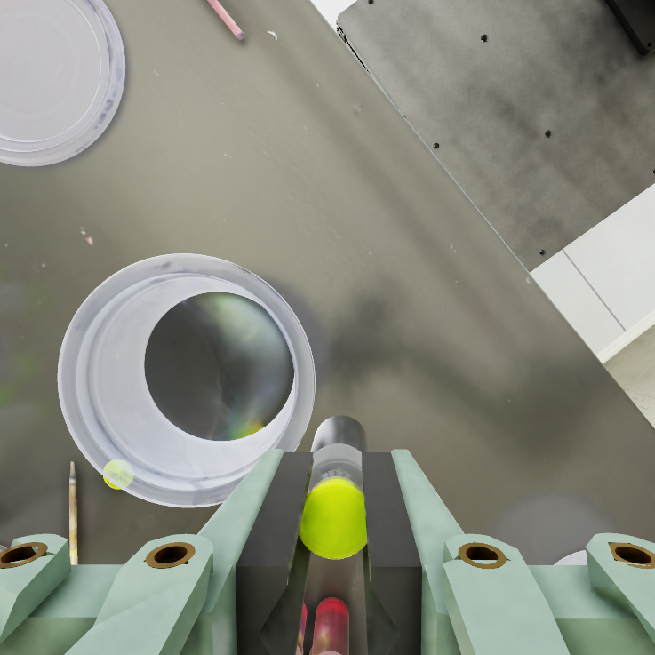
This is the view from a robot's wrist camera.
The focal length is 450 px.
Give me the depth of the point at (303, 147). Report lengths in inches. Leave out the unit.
9.3

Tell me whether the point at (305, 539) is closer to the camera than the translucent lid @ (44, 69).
yes

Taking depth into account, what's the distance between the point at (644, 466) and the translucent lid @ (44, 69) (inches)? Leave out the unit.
14.8

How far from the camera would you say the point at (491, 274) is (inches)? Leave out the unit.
9.2

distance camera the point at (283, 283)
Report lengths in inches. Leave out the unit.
9.4

